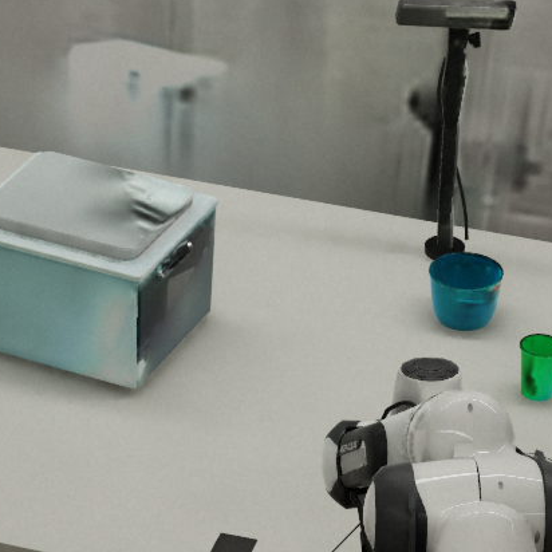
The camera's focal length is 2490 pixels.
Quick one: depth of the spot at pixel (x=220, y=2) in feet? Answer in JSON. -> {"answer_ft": 12.9}
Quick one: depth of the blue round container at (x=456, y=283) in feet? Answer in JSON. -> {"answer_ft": 12.1}
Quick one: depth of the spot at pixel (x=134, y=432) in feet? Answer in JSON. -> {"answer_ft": 11.1}
